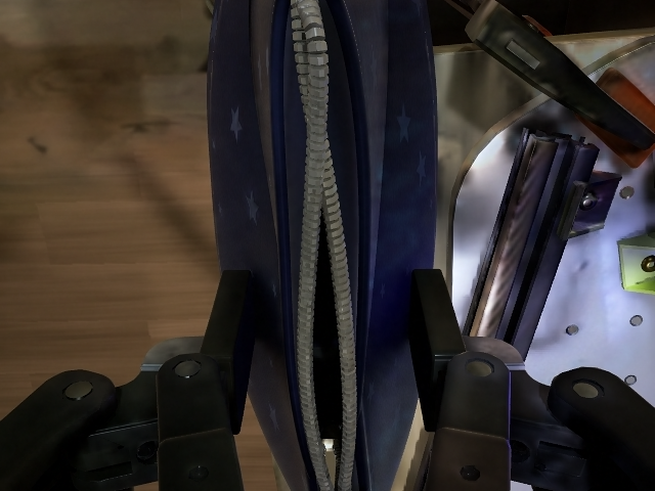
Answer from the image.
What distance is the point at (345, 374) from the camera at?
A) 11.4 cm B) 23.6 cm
A
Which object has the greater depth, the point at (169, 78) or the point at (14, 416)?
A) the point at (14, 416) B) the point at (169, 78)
B
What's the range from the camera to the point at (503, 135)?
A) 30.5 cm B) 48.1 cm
A
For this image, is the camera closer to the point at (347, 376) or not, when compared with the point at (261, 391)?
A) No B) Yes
B
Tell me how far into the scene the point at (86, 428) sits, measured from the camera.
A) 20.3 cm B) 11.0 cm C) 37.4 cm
B
